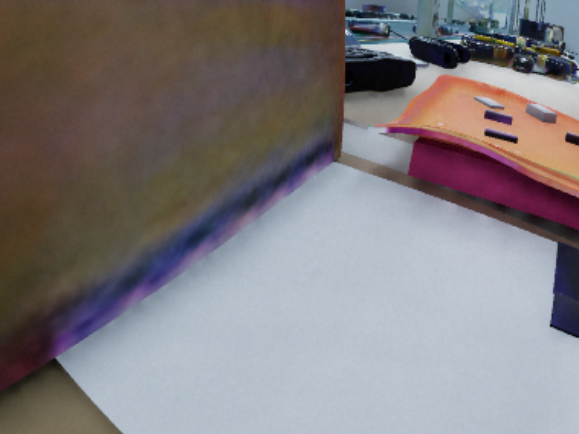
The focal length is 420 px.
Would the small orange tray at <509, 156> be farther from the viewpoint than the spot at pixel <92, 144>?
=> yes
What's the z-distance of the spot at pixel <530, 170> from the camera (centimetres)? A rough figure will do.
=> 13cm or so.
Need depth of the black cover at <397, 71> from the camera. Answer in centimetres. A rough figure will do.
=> Somewhere near 30cm.
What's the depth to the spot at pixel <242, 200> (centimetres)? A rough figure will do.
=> Roughly 12cm.
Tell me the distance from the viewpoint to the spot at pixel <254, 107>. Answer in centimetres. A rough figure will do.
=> I'd estimate 11cm.
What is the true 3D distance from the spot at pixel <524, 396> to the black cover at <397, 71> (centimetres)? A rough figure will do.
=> I get 27cm.
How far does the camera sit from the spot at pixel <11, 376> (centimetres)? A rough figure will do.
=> Approximately 6cm.
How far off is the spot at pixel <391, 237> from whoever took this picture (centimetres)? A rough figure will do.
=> That's 13cm.
